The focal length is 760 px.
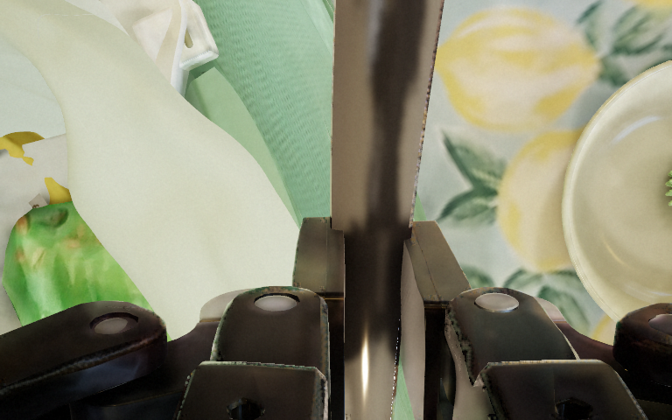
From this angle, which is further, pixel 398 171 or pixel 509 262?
pixel 509 262

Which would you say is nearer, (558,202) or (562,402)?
(562,402)

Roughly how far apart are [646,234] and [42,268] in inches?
12.62

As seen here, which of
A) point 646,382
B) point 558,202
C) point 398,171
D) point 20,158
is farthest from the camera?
point 558,202

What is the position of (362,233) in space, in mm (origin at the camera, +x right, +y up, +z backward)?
(4, -4, -121)

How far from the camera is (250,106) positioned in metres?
0.24

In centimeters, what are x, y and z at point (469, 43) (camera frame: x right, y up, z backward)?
(7.5, 9.4, -42.9)

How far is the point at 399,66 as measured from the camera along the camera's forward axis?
118 mm

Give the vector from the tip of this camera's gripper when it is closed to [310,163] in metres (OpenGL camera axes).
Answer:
(-0.015, 0.028, -0.134)

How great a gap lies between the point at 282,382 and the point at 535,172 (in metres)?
0.39

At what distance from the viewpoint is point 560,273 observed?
0.44 meters

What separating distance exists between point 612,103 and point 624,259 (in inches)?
4.11

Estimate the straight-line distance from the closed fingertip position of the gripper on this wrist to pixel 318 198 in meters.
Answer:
0.13

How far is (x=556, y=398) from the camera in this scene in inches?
2.46

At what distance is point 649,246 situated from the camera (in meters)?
0.43

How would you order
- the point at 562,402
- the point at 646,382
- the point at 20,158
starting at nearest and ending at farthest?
1. the point at 562,402
2. the point at 646,382
3. the point at 20,158

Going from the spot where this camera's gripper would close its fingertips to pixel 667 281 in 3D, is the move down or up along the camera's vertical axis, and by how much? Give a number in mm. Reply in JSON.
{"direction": "down", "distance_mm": 29}

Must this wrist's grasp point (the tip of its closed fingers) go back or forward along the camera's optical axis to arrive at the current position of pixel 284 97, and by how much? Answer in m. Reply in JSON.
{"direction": "forward", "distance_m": 0.133}

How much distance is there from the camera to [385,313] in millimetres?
123

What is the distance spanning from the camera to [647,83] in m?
0.38

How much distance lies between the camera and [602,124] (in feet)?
1.31

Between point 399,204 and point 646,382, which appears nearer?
point 646,382

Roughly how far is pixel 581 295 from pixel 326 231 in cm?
34.7

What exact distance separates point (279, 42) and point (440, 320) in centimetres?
20.6

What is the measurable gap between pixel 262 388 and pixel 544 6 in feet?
1.32

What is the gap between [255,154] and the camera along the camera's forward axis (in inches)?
8.32

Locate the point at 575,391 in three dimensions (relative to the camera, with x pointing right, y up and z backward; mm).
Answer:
(20, -15, -63)
